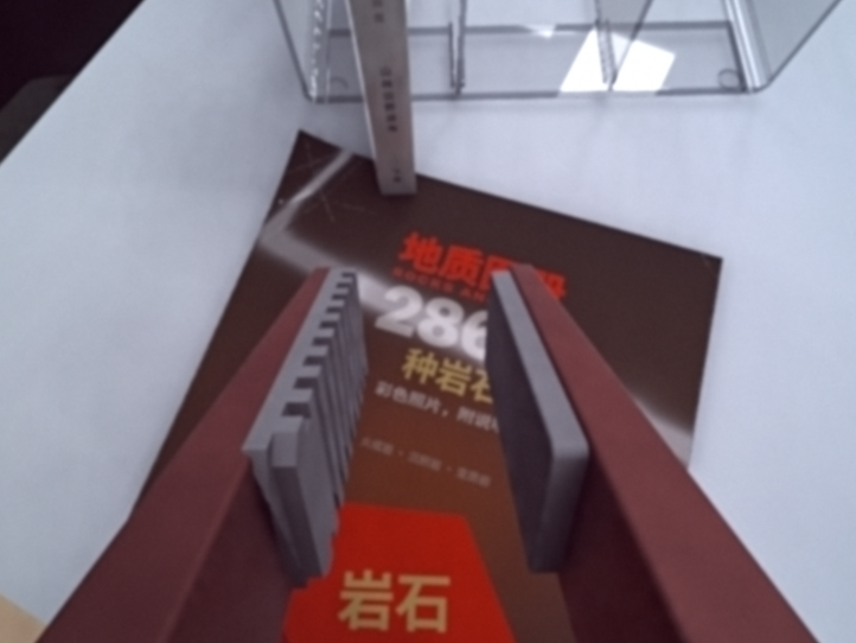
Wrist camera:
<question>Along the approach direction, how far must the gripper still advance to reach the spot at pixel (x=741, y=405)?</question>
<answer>8.0 cm</answer>
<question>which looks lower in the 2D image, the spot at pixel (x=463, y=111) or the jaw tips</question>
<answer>the jaw tips</answer>
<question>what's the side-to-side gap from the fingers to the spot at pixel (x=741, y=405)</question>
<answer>right 13.7 cm</answer>
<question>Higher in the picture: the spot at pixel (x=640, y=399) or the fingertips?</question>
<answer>the fingertips</answer>
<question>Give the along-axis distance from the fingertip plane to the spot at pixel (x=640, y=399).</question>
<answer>7.8 cm</answer>
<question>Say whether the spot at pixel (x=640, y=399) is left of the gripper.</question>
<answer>no</answer>
